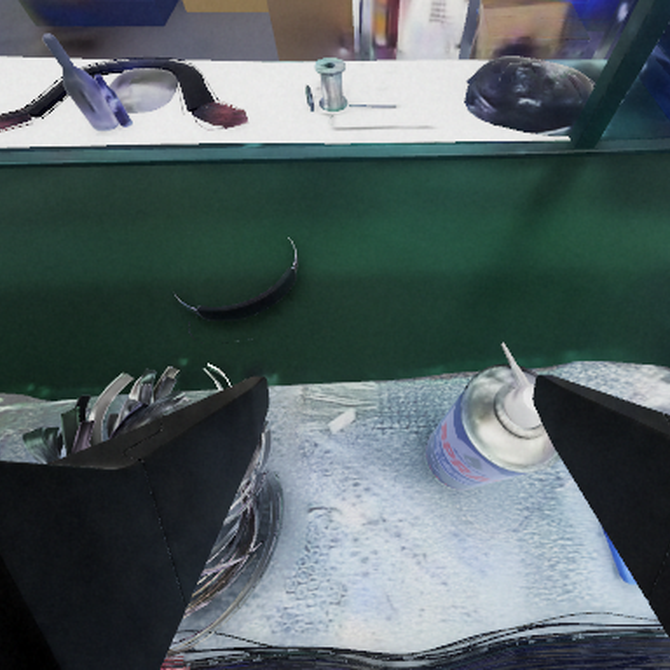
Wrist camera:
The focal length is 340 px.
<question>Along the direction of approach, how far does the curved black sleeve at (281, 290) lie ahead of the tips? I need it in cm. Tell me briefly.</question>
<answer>Looks like 34.1cm.</answer>
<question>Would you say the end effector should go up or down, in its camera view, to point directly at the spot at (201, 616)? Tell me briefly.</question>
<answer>That's a move down.</answer>
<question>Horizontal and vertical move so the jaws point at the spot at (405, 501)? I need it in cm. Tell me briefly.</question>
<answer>2.1cm to the right and 21.1cm down, then it's aligned.</answer>
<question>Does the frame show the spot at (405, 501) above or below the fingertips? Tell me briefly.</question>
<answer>In the frame, the spot at (405, 501) is below the fingertips.</answer>
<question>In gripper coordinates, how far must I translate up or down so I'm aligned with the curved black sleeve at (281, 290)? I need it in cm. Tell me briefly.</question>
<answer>The gripper should go 4.1cm down.</answer>
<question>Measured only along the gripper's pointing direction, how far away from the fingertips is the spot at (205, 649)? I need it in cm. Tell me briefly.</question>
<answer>7.6cm more.</answer>
